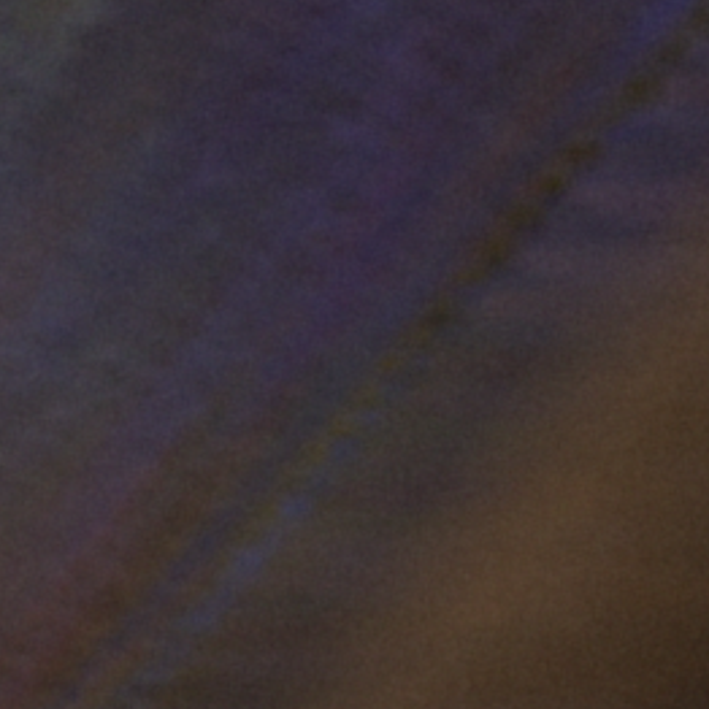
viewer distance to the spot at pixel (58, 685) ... 88.6cm
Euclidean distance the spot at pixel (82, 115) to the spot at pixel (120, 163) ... 1.5cm
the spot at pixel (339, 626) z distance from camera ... 87.8cm
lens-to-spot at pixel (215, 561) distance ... 85.1cm
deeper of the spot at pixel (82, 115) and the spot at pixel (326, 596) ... the spot at pixel (326, 596)
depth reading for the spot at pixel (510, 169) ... 75.0cm
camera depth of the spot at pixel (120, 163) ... 73.5cm
